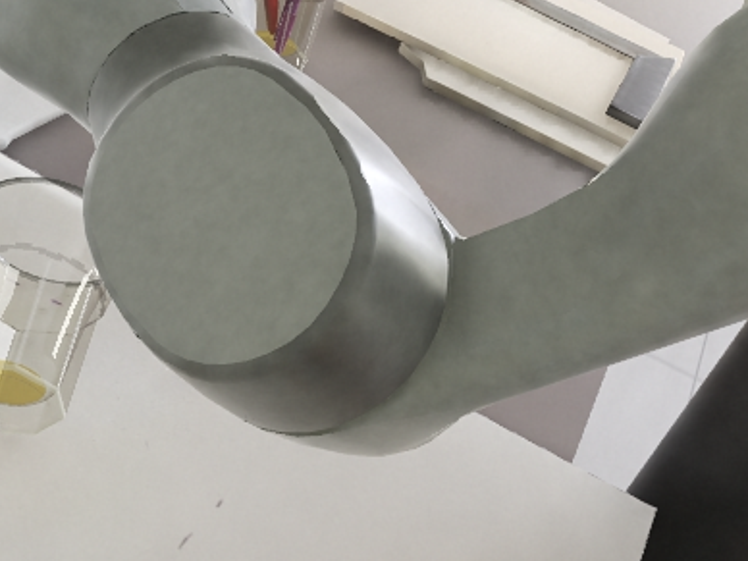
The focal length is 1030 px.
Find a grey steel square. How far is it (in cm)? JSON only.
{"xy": [639, 83], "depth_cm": 103.3}
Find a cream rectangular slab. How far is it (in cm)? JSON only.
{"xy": [575, 70], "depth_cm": 103.0}
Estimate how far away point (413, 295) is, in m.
0.290
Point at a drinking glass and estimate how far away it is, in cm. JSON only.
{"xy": [33, 330], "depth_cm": 51.7}
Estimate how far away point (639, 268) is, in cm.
29.3
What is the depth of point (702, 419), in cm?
68.8
